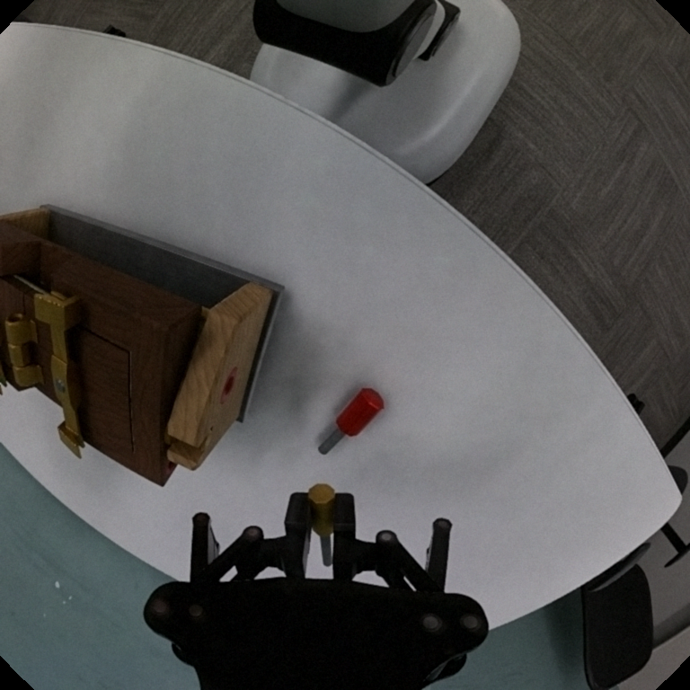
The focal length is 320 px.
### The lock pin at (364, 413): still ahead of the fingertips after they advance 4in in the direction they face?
no

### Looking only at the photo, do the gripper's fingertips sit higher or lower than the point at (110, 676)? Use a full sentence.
The gripper's fingertips are higher in the photo.

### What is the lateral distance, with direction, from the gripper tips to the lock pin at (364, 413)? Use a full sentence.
The sideways correction needed to align the end effector with the lock pin at (364, 413) is 0.8in to the right.

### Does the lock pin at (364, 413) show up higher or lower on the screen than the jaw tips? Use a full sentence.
In the shot, the lock pin at (364, 413) appears higher than the jaw tips.

